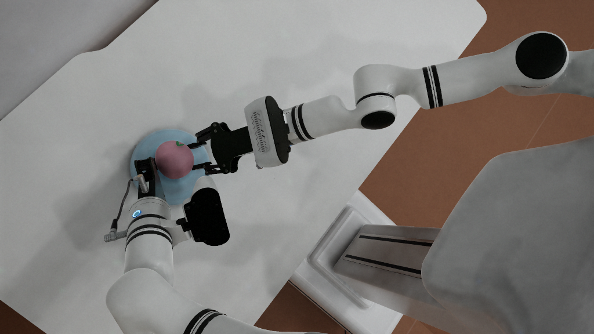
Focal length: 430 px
the pink peach at pixel (176, 166) depth from viewpoint ... 71.5 centimeters.
3D distance between the pink peach at pixel (176, 166) and pixel (344, 283) ... 84.2 centimeters.
nearest pick (pixel (380, 231), pixel (543, 256)) ... Pixel (543, 256).
pixel (344, 283) observed depth ... 138.0 centimeters.
